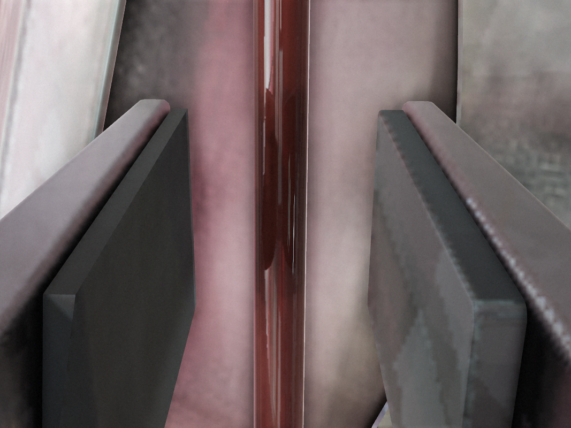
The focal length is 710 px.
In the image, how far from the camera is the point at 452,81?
0.11 meters

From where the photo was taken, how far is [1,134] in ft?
0.34

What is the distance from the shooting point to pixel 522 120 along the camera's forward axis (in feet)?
0.37

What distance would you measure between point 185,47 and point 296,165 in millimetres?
30

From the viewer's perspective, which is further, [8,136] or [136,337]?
[8,136]

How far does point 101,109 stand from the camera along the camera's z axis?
0.329ft

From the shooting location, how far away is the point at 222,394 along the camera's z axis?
4.88 inches

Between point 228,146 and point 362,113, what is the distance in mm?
22

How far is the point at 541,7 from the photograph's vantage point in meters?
0.11

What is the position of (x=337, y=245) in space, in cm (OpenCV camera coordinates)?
(0.9, 0.5, 11.9)

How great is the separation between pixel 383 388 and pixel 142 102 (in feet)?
0.22

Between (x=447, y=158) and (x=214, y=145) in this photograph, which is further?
(x=214, y=145)

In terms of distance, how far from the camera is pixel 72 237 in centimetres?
5.0

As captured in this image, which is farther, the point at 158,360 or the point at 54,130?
the point at 54,130

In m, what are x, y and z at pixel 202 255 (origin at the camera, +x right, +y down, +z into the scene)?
(-0.014, 0.007, 0.119)

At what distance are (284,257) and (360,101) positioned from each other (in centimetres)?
3.0

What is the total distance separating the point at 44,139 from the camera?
0.10 metres

